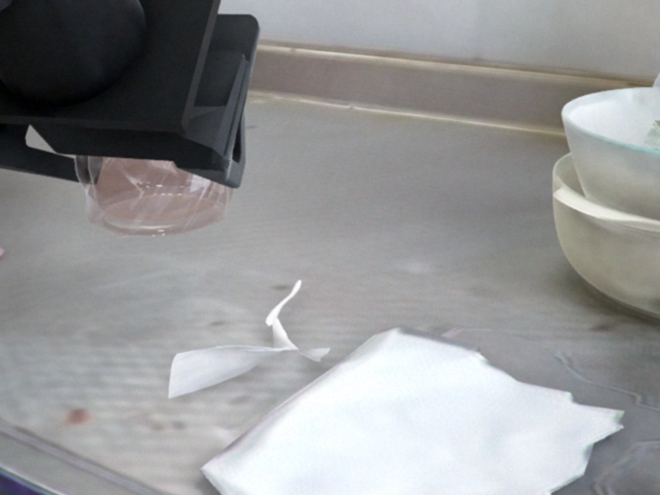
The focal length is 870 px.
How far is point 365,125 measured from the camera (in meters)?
0.812

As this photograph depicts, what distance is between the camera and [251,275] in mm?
495

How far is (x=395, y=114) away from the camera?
0.850 metres

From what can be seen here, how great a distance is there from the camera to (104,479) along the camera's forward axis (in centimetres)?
31.6

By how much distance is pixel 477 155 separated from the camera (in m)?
0.719

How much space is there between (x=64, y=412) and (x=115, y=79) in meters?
0.146

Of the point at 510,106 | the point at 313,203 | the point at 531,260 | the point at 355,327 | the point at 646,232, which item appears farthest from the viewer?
the point at 510,106

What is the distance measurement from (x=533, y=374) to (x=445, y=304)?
7.8 centimetres

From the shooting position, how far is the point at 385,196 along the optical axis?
62.5 cm

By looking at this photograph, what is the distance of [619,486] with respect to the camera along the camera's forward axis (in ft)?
1.055

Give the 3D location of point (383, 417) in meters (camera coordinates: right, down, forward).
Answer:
(0.021, 0.068, 0.349)

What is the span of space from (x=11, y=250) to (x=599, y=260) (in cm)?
34.0

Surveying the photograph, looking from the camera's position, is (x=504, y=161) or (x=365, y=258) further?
(x=504, y=161)

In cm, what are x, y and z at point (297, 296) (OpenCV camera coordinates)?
(-1.7, 2.7, 47.0)

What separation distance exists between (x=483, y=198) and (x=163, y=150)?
34.6cm

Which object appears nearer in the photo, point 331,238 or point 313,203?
point 331,238

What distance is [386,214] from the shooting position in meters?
0.590
